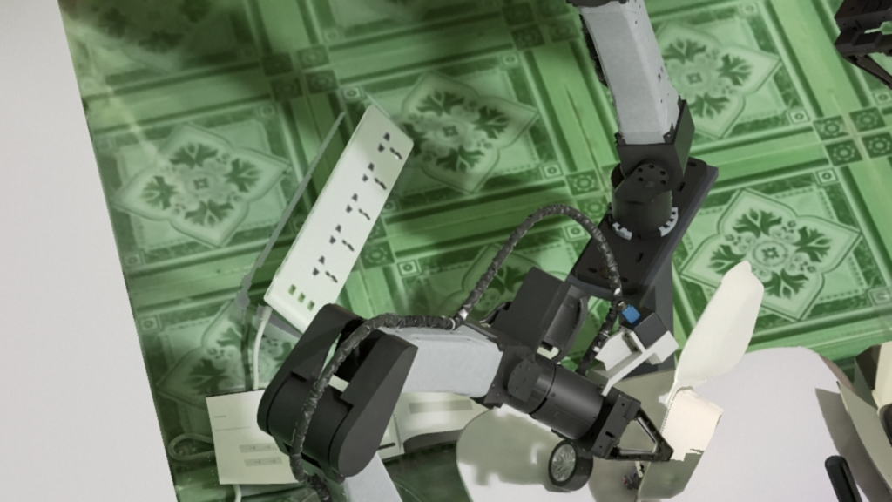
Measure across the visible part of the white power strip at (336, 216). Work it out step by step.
Physical span ≈ 7.2 cm
Endpoints: (314, 204), (368, 235)
Span in the image = √((368 - 314)² + (235 - 204)²) = 62 px
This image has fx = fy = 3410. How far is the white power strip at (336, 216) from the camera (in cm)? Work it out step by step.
Distance from the camera = focal length · physical span / span in the image = 3410 · 7.2 / 62 = 396.0 cm
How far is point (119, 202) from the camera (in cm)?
402.6
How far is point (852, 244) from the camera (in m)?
3.90
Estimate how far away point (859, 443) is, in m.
3.36
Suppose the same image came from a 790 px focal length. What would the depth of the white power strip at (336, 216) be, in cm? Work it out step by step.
Distance from the camera = focal length · physical span / span in the image = 790 · 7.2 / 62 = 91.7 cm
